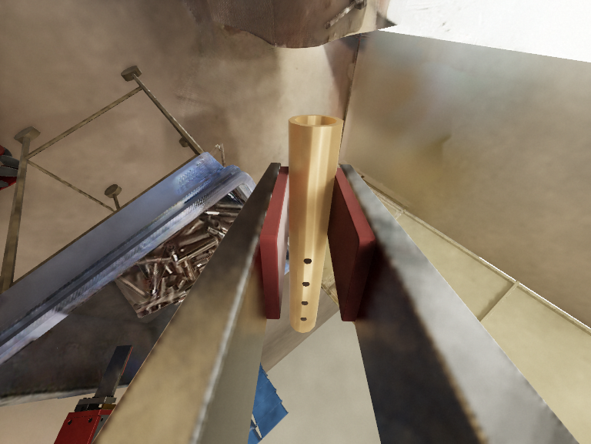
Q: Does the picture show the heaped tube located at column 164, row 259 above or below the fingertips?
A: Below
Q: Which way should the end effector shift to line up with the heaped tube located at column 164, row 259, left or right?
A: Left
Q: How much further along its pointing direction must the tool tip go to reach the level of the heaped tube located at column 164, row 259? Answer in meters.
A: 0.226 m
